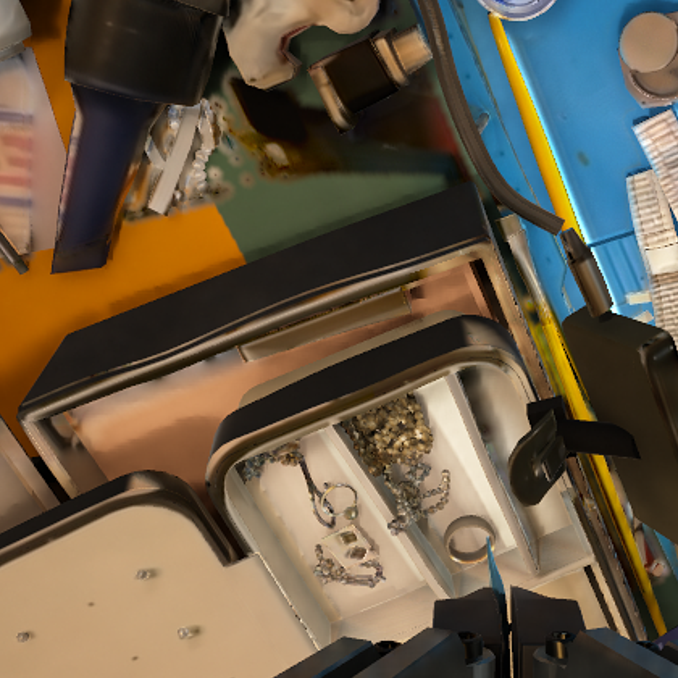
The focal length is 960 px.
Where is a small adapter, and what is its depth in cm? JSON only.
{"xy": [396, 62], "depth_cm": 32.5}
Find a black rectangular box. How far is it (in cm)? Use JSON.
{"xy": [622, 396], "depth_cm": 25.9}
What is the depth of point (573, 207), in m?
0.362
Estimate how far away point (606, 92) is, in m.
0.341
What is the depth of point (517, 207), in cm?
24.3
